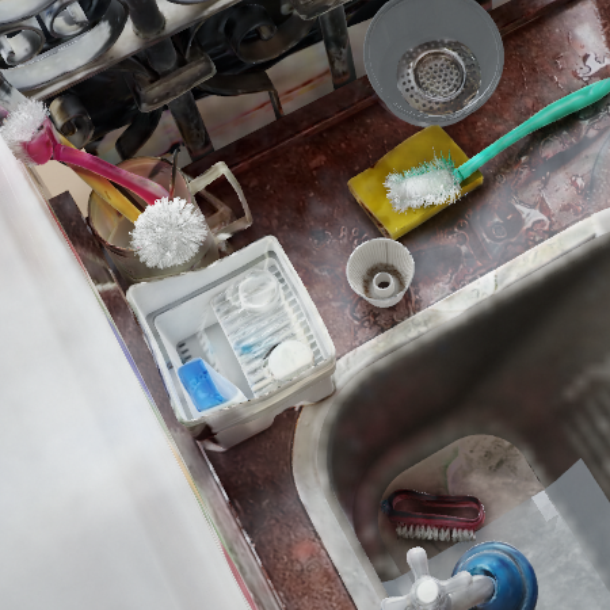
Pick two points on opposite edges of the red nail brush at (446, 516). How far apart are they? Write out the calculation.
True size ≈ 9.8 cm
Opposite edges: (386, 514), (485, 518)
Apparent size = √((485 − 386)² + (518 − 514)²) = 99 px
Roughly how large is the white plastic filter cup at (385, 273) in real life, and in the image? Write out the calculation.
True size ≈ 6.0 cm
Opposite edges: (353, 252), (407, 288)
Apparent size = √((407 − 353)² + (288 − 252)²) = 65 px
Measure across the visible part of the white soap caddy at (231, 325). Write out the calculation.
True size ≈ 14.7 cm
Opposite edges: (207, 265), (272, 423)
Apparent size = √((272 − 207)² + (423 − 265)²) = 171 px
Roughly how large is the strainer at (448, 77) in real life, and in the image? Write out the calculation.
True size ≈ 8.1 cm
Opposite edges: (395, 77), (481, 77)
Apparent size = 481 − 395 = 86 px
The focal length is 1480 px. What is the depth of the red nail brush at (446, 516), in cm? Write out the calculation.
Distance = focal length × true size ÷ apparent size = 1480 × 9.8 ÷ 99 = 146.5 cm
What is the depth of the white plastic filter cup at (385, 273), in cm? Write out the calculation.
Distance = focal length × true size ÷ apparent size = 1480 × 6.0 ÷ 65 = 136.6 cm
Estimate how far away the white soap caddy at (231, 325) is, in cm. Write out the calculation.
Distance = focal length × true size ÷ apparent size = 1480 × 14.7 ÷ 171 = 127.2 cm
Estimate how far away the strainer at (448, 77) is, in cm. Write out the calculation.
Distance = focal length × true size ÷ apparent size = 1480 × 8.1 ÷ 86 = 139.4 cm
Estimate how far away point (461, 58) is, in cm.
141.1
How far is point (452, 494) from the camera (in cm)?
149.9
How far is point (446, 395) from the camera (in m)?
1.481
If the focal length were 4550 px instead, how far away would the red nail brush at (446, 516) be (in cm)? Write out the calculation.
Distance = focal length × true size ÷ apparent size = 4550 × 9.8 ÷ 99 = 450.4 cm
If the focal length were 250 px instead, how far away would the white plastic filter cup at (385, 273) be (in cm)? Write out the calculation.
Distance = focal length × true size ÷ apparent size = 250 × 6.0 ÷ 65 = 23.1 cm
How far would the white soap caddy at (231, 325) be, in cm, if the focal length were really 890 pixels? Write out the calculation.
Distance = focal length × true size ÷ apparent size = 890 × 14.7 ÷ 171 = 76.5 cm
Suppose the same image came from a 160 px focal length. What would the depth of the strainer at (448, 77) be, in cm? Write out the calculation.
Distance = focal length × true size ÷ apparent size = 160 × 8.1 ÷ 86 = 15.1 cm
